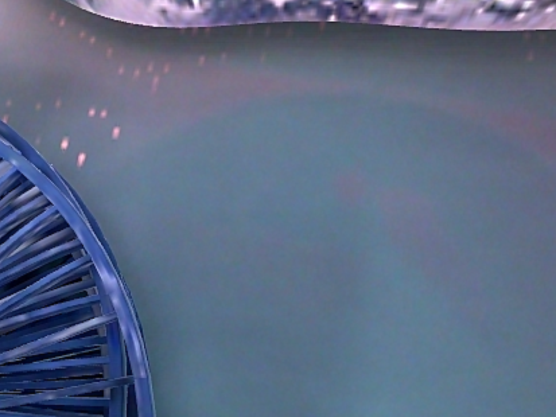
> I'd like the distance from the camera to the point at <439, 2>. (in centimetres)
13.8
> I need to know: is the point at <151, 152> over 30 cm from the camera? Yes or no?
No.
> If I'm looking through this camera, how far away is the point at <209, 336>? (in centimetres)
14.0
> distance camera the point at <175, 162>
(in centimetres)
15.2
